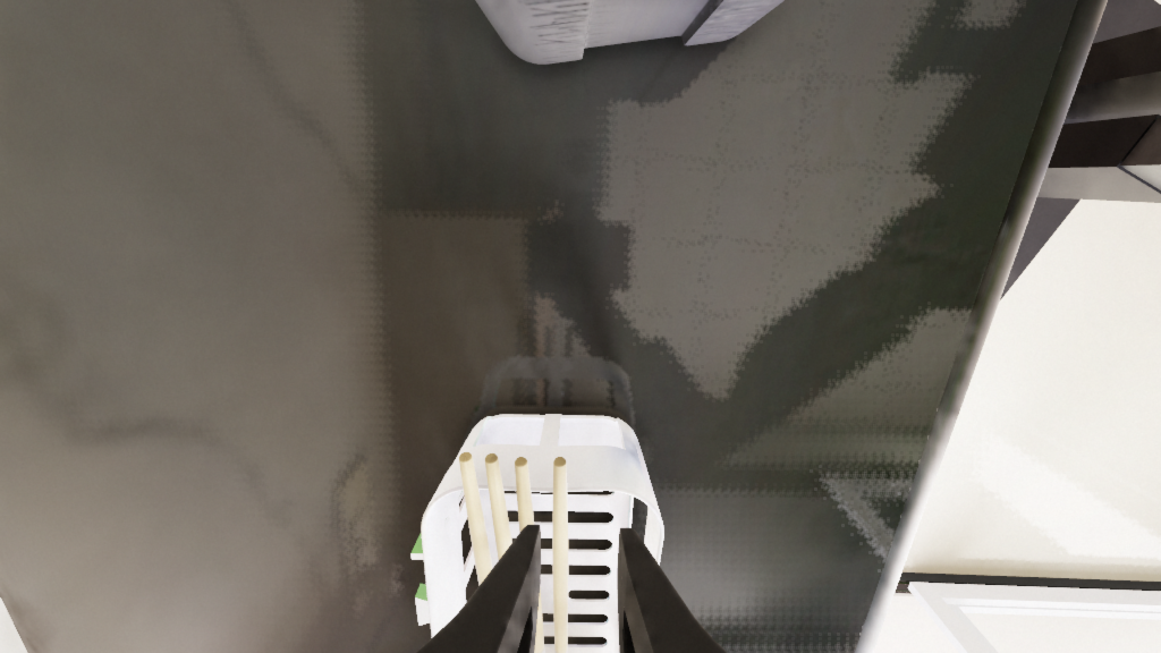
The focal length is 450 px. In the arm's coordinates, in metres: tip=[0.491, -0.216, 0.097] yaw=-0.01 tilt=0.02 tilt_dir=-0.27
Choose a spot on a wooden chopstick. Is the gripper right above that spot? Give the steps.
Wooden chopstick: at (494, 486)
Spot straight below the gripper: (579, 338)
Gap right in the image ≈ -0.031 m
Gap up in the image ≈ -0.031 m
Image right, in the arm's axes = (cos(yaw), sin(yaw)) = (cos(-0.01), sin(-0.01)) = (1.000, -0.010)
Image up, in the arm's axes = (-sin(yaw), cos(yaw)) = (0.010, 1.000)
Move = gap right × image right + gap up × image up = -0.031 × (1.000, -0.010) + (-0.031) × (0.010, 1.000) = (-0.031, -0.031) m
Target = tip + move = (0.491, -0.216) + (-0.031, -0.031) = (0.460, -0.247) m
Length of the move = √((-0.031)² + (-0.031)²) = 0.044 m
Lined up (within 0.02 m)? 0.044 ≥ 0.02, so no
